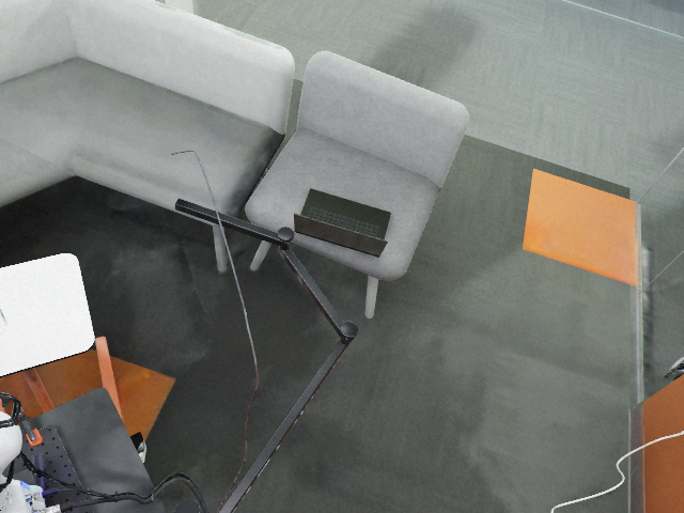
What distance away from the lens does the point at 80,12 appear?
2.520m

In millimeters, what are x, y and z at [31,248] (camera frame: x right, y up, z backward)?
(-1337, 35, -2636)

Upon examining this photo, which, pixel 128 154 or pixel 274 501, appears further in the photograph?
pixel 128 154

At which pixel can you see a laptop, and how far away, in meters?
(366, 237), 2.130 meters

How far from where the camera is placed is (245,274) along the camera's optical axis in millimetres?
2737

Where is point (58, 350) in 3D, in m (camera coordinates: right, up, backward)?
(-0.809, -0.267, -1.745)

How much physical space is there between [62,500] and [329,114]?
1.749 metres

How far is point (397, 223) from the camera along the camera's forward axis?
8.024 ft

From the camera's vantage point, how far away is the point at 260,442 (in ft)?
7.594

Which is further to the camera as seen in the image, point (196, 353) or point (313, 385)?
point (196, 353)

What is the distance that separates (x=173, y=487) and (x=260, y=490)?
1.003ft

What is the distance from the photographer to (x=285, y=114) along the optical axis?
2.630 meters

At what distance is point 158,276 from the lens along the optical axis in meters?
2.659

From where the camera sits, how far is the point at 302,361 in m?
2.536

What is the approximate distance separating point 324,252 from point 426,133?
0.641 metres

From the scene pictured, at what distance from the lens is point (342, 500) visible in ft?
7.356

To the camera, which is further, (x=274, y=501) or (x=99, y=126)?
(x=99, y=126)

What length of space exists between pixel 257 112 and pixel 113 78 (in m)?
0.650
